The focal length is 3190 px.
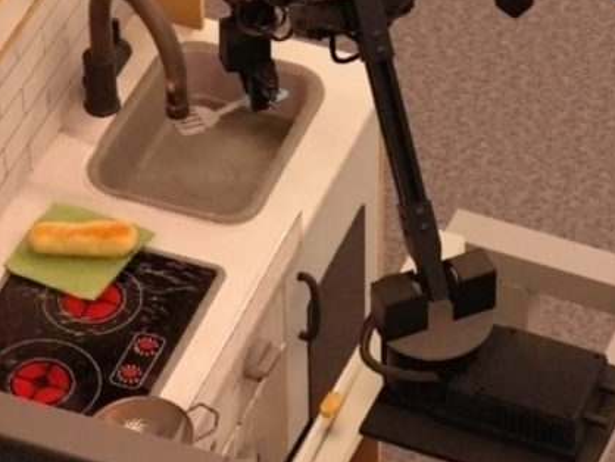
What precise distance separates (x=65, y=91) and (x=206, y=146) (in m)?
0.17

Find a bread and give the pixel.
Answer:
(91, 244)

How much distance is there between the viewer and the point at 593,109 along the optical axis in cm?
410.8

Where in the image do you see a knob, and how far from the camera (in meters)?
(262, 362), 2.987 meters

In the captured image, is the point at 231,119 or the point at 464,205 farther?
the point at 464,205

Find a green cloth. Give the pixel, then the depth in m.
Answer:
(86, 284), 2.971 m

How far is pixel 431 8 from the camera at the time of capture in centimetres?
425.7

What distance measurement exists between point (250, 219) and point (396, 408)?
0.30 m

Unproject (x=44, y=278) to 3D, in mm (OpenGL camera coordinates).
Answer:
(-245, -45, -2978)

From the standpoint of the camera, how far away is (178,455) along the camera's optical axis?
8.254 feet

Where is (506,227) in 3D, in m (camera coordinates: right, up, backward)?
(0.190, 0.003, -3.035)

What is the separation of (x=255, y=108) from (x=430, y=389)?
426 mm

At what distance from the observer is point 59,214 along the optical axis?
9.981 ft

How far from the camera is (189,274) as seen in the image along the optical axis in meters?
2.99

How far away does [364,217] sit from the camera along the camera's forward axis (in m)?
3.26

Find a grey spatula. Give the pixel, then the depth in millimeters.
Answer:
(208,114), 3114 millimeters

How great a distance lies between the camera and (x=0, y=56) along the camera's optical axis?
2.78 meters

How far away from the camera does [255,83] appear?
3.07 meters

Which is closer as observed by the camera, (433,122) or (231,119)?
(231,119)

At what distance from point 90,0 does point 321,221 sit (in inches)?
12.29
